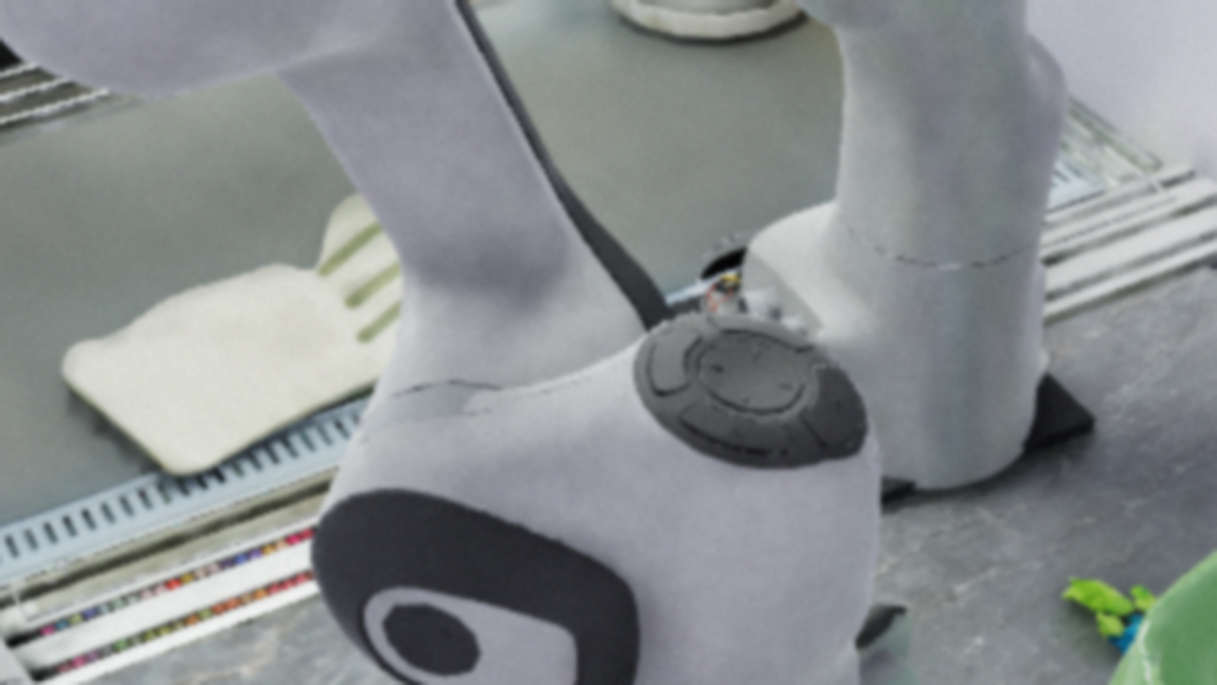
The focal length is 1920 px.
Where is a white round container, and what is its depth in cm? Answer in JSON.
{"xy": [717, 20], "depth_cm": 140.5}
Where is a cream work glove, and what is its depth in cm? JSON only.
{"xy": [309, 331], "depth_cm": 116.2}
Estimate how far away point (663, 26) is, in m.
1.42
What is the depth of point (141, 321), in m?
1.17
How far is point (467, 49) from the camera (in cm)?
59.8
